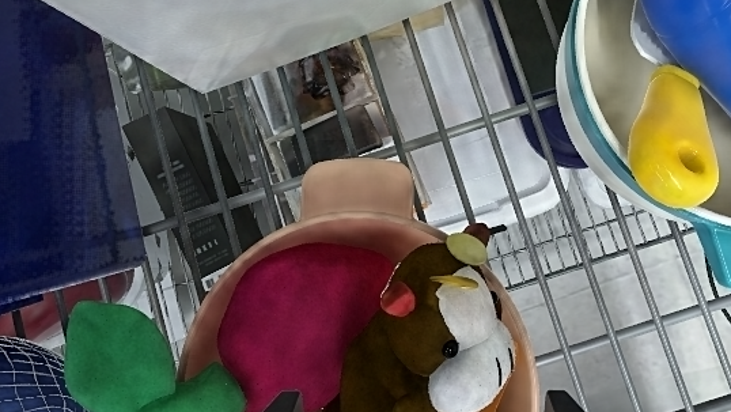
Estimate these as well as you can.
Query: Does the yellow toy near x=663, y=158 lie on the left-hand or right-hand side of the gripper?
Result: right
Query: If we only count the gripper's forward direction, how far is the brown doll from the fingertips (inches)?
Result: 1.3 inches
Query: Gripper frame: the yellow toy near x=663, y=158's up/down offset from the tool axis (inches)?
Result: 1.5 inches up
